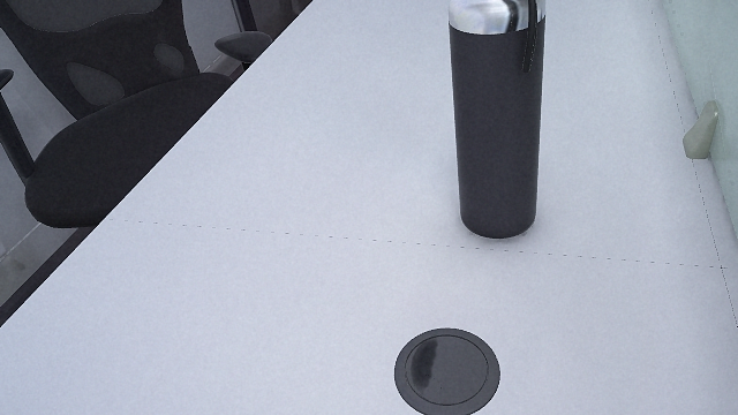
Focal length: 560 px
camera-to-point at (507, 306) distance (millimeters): 440
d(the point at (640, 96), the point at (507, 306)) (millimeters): 363
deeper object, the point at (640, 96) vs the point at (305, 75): point at (305, 75)
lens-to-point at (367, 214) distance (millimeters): 556
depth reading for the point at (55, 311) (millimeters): 513
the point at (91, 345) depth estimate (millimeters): 473
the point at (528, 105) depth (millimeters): 420
